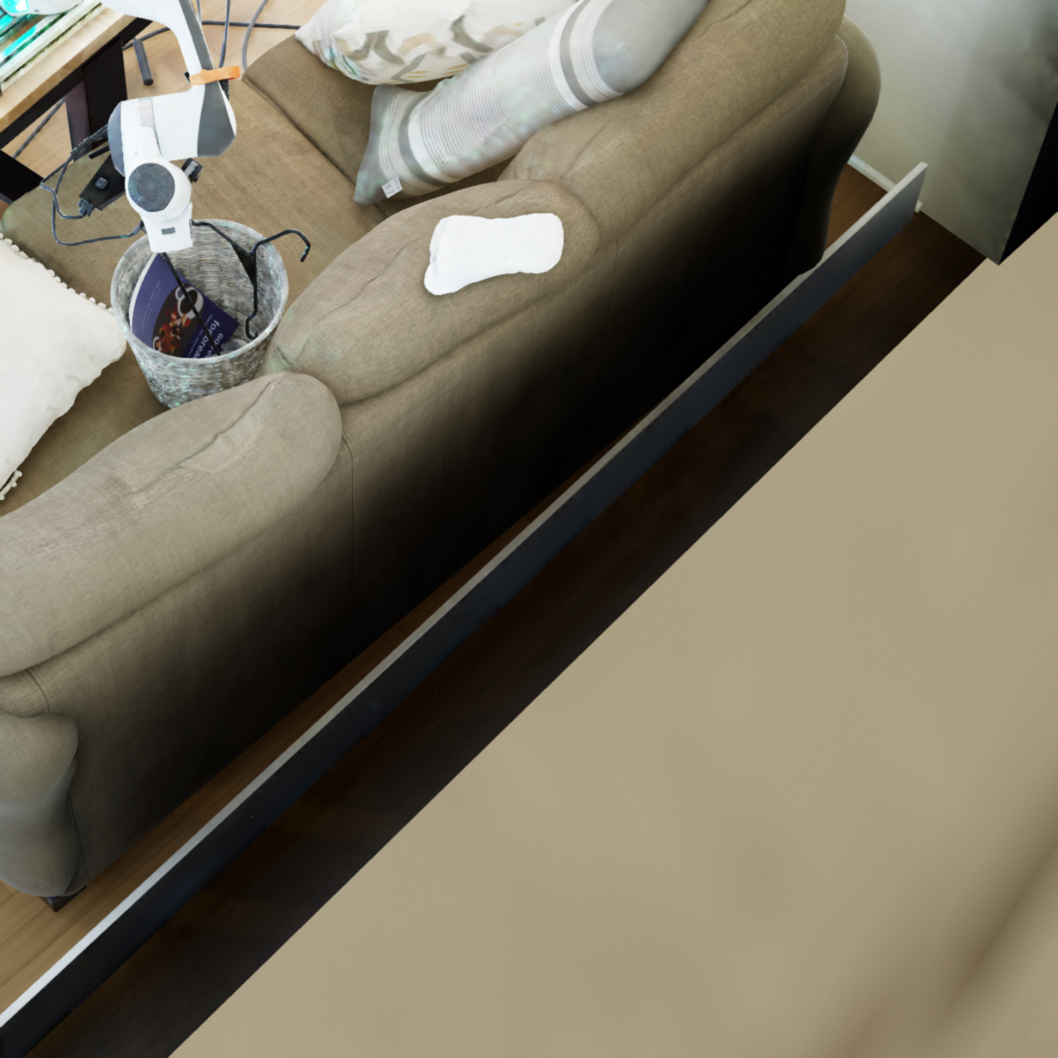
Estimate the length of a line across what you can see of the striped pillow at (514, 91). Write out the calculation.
Real size ≈ 64.5 cm
Opposite edges: (363, 155), (701, 13)
Apparent size = √((701 − 363)² + (155 − 13)²) = 367 px
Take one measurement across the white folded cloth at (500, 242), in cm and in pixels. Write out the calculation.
Real size ≈ 21.6 cm
Opposite edges: (429, 258), (562, 229)
Apparent size = √((562 − 429)² + (258 − 229)²) = 136 px
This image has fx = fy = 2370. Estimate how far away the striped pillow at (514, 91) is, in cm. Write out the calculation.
Distance from the camera = focal length × real size / apparent size = 2370 × 64.5 / 367 = 416.5 cm
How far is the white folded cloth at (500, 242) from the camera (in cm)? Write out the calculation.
Distance from the camera = focal length × real size / apparent size = 2370 × 21.6 / 136 = 376.4 cm
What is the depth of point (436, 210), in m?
3.791
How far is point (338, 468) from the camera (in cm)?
363.7
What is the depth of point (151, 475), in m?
3.454
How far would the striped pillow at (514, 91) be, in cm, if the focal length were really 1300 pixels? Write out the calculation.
Distance from the camera = focal length × real size / apparent size = 1300 × 64.5 / 367 = 228.5 cm
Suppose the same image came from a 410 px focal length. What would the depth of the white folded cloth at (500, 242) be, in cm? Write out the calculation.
Distance from the camera = focal length × real size / apparent size = 410 × 21.6 / 136 = 65.1 cm
